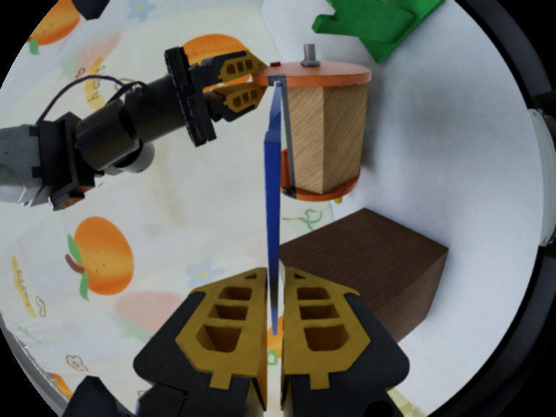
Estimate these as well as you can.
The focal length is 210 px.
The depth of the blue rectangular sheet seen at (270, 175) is 1.7 inches.
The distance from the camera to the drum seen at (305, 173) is 9.1 inches.
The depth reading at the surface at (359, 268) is 7.7 inches.
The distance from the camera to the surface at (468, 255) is 5.9 inches.
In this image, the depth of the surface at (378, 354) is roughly 1.3 inches.
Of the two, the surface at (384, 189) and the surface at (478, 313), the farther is the surface at (384, 189).
